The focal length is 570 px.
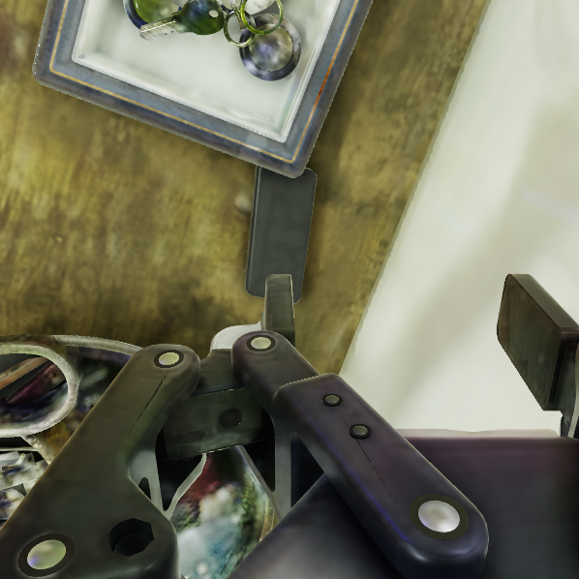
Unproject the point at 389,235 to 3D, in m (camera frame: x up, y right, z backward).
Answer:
(0.039, 0.073, -0.414)

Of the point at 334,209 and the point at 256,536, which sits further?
the point at 256,536

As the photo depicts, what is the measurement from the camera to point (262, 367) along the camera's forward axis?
0.110 meters

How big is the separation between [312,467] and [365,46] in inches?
12.76

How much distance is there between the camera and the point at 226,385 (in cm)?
11.5

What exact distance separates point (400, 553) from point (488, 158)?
0.971ft

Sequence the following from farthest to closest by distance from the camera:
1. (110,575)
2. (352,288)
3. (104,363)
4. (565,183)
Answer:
(352,288) > (104,363) > (565,183) > (110,575)

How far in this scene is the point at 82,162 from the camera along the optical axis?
0.362 meters

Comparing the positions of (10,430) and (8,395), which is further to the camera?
(8,395)

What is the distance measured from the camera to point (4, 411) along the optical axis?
385 mm

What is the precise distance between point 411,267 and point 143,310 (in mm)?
188

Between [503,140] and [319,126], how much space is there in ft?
0.353

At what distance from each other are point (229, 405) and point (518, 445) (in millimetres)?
55

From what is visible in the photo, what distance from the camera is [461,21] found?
14.43 inches

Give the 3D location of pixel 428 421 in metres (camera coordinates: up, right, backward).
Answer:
(-0.074, 0.078, -0.321)

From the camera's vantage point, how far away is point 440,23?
0.365m

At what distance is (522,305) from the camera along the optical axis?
15.0 centimetres

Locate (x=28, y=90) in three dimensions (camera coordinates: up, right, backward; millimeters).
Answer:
(118, -155, -342)

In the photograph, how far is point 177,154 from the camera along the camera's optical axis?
0.370 m

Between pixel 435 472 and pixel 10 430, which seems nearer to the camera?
pixel 435 472

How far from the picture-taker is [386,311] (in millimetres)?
405

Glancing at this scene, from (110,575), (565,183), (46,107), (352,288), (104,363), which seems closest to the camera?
(110,575)

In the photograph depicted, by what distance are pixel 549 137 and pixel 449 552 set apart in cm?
26.0
